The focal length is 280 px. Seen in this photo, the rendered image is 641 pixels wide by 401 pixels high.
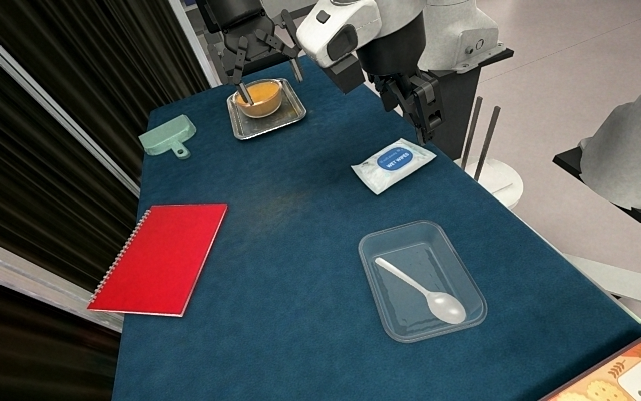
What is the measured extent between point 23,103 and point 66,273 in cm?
41.5

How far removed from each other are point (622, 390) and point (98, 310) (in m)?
0.64

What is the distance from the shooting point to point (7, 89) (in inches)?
23.86

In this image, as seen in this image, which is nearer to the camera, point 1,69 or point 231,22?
point 231,22

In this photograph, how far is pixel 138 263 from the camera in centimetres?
48.4

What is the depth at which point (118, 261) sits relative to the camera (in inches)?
19.49

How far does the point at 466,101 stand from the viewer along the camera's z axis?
781 millimetres

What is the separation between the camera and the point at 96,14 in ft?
2.53

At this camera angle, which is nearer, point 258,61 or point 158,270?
point 158,270

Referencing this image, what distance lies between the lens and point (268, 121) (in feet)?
2.37

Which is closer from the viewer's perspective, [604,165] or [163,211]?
[604,165]

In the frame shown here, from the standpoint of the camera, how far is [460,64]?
69.3 cm

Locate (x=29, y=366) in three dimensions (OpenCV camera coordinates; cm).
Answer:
(-41.3, 23.5, 40.2)

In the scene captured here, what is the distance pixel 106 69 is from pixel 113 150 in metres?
0.23

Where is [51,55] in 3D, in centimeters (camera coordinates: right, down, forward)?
(-67.0, -36.0, 70.7)

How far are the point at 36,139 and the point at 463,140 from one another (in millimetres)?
1103

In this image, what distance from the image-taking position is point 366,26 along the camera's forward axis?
0.26 m

